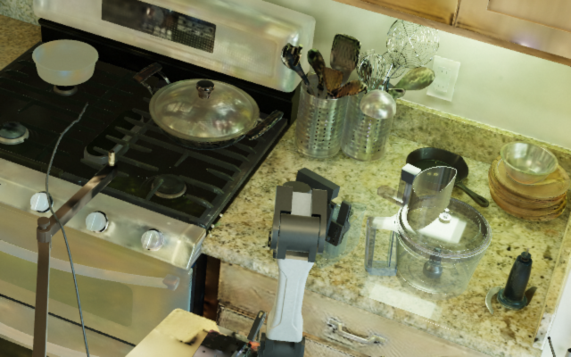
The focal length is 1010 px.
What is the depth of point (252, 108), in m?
2.534
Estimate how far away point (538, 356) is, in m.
2.082
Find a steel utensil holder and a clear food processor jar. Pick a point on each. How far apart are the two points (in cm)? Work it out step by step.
Steel utensil holder: at (305, 109), depth ≈ 249.0 cm
Clear food processor jar: at (409, 269), depth ≈ 216.1 cm
Difference in the image plane ≈ 42.1 cm
Depth difference = 249.0 − 216.1 = 32.9 cm
Distance = √(difference in the image plane² + depth difference²) = √(42.1² + 32.9²) = 53.4 cm
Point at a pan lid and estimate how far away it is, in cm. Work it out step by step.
Position in the image: (176, 112)
Edges: (149, 110), (258, 110)
Apparent size = 258 − 149 = 109 px
Physical size ≈ 27.1 cm
Distance from the camera = focal length × physical size ÷ apparent size = 1010 × 27.1 ÷ 109 = 251.1 cm
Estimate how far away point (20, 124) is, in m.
2.540
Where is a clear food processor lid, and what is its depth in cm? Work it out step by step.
Position in the image: (426, 192)
Edges: (405, 164), (463, 256)
Apparent size = √((463 − 405)² + (256 − 164)²) = 109 px
Physical size ≈ 22.9 cm
Distance from the camera = focal length × physical size ÷ apparent size = 1010 × 22.9 ÷ 109 = 212.2 cm
